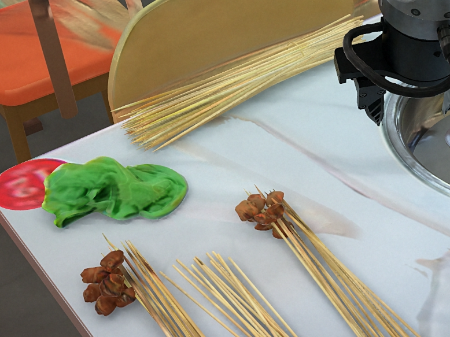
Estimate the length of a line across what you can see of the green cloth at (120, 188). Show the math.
Real size ~ 15.8 cm
Edges: (45, 195), (187, 182)
Apparent size = sqrt((187 - 45)**2 + (195 - 182)**2) = 143 px
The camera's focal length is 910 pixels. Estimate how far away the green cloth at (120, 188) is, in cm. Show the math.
Distance = focal length * real size / apparent size = 910 * 15.8 / 143 = 100.5 cm
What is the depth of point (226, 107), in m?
1.15
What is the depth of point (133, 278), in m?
0.92
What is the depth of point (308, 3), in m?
1.38
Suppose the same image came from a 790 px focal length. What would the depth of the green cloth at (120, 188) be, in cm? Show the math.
Distance = focal length * real size / apparent size = 790 * 15.8 / 143 = 87.3 cm
